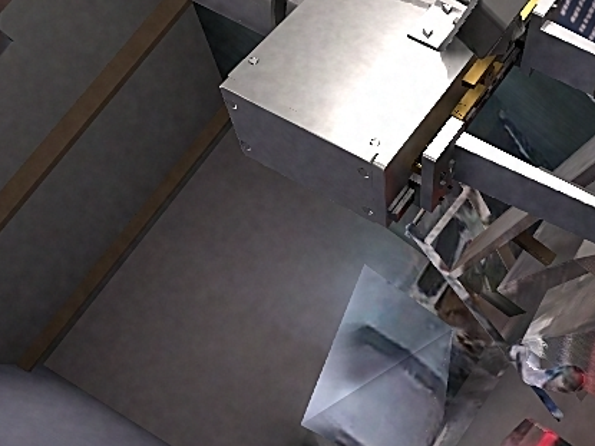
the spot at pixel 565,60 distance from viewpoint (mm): 300
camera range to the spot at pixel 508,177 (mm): 260
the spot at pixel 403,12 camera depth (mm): 301
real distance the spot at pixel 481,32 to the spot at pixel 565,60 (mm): 67
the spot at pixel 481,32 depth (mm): 263
